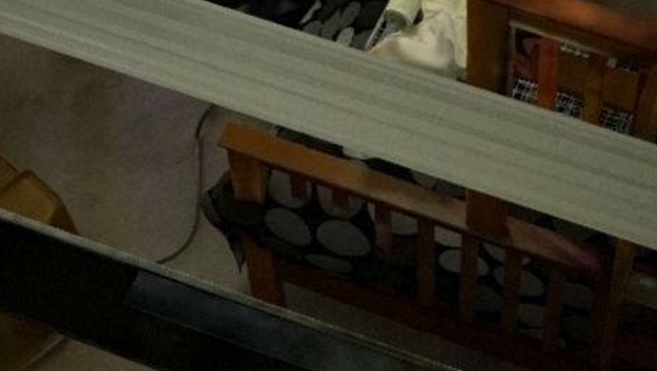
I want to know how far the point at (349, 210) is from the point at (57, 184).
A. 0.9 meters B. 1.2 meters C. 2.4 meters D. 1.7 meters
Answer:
B
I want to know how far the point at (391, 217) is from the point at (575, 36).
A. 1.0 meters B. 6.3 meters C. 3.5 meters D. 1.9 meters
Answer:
A
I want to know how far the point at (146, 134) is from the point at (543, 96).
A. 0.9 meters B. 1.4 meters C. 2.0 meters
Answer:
C
